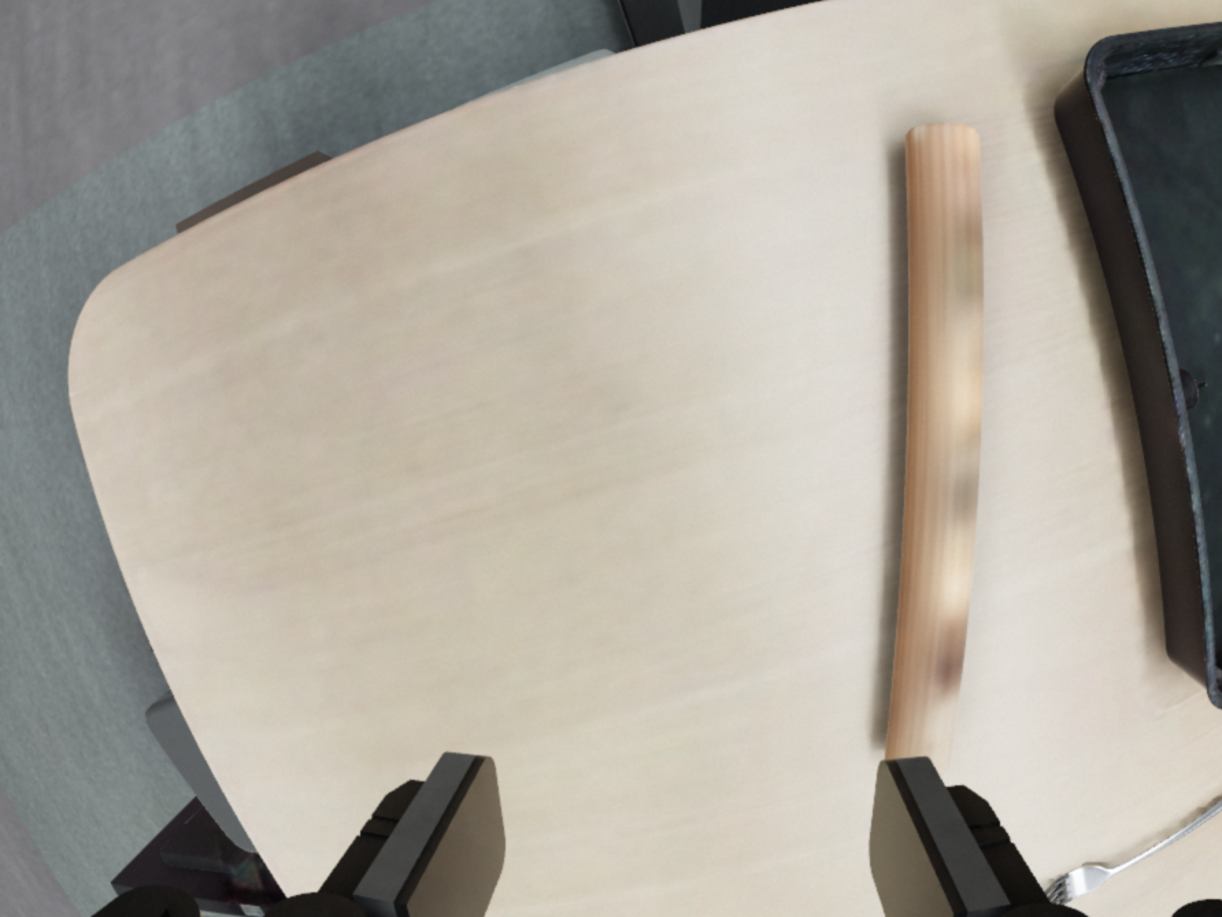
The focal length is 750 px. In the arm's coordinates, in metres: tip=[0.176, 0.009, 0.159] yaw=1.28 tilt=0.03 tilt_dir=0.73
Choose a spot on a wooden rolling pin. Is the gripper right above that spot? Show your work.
Wooden rolling pin: at (940, 500)
Spot straight below the gripper: (685, 526)
Gap right in the picture ≈ 0.087 m
Gap up in the picture ≈ 0.015 m
Picture right, in the arm's axes = (cos(yaw), sin(yaw)) = (cos(1.28), sin(1.28)) = (0.287, 0.958)
Picture up, in the arm's axes = (-sin(yaw), cos(yaw)) = (-0.958, 0.287)
Move = gap right × picture right + gap up × picture up = 0.087 × (0.287, 0.958) + 0.015 × (-0.958, 0.287) = (0.011, 0.088) m
Target = tip + move = (0.176, 0.009) + (0.011, 0.088) = (0.187, 0.097) m
Distance to move = √(0.011² + 0.088²) = 0.089 m
Lined up (within 0.02 m)? 0.089 ≥ 0.02, so no
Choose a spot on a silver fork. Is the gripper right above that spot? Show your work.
Silver fork: at (1091, 882)
Spot straight below the gripper: (685, 526)
Gap right in the picture ≈ 0.205 m
Gap up in the picture ≈ -0.201 m
Picture right, in the arm's axes = (cos(yaw), sin(yaw)) = (cos(1.28), sin(1.28)) = (0.287, 0.958)
Picture up, in the arm's axes = (-sin(yaw), cos(yaw)) = (-0.958, 0.287)
Move = gap right × picture right + gap up × picture up = 0.205 × (0.287, 0.958) + (-0.201) × (-0.958, 0.287) = (0.251, 0.139) m
Target = tip + move = (0.176, 0.009) + (0.251, 0.139) = (0.427, 0.148) m
Distance to move = √(0.251² + 0.139²) = 0.287 m
Lined up (within 0.02 m)? 0.287 ≥ 0.02, so no
